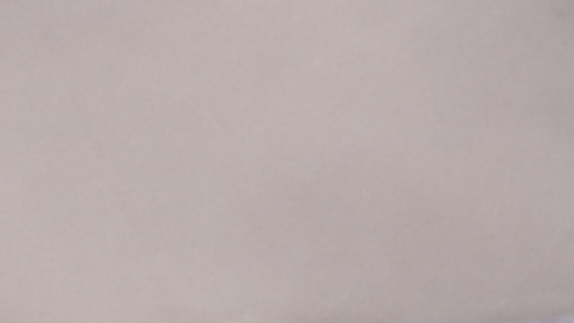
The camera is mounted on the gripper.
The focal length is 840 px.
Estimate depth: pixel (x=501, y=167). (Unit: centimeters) 16.9cm
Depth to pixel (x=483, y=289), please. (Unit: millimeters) 180mm
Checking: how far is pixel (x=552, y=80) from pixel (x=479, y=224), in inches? 1.3in
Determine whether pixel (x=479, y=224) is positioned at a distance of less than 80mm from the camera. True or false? False
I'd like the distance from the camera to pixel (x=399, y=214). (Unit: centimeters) 17.2cm
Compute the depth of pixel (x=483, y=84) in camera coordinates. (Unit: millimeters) 162mm
